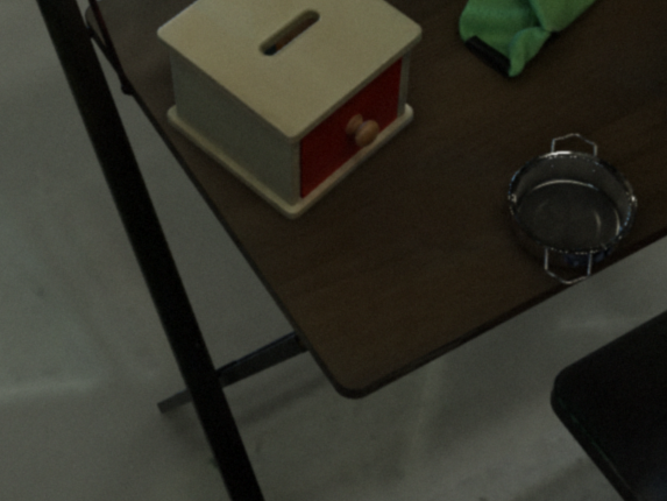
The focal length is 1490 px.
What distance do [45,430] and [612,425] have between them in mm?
998

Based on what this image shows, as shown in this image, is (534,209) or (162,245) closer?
(534,209)

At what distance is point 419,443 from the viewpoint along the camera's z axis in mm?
1855

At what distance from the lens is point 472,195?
120.4cm

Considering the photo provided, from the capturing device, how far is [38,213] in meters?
2.040

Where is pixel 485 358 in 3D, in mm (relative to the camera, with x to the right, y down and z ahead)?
(197, 139, 1928)

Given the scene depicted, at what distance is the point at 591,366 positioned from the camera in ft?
3.450

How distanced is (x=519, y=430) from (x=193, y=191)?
562 millimetres

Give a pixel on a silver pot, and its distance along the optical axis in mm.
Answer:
(591, 209), 1197 mm

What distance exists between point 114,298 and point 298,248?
83.8 centimetres

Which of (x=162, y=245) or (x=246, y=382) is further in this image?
(x=246, y=382)

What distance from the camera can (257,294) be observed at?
1.975 metres

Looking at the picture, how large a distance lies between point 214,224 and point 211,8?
0.892 metres

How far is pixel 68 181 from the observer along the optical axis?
2073 millimetres

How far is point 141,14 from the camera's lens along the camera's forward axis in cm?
130.8

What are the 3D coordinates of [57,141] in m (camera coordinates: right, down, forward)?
(-0.391, -0.154, 2.113)

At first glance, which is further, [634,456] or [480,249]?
[480,249]

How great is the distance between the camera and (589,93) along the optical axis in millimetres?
1267

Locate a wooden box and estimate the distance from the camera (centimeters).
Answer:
(313, 112), 110.7 centimeters
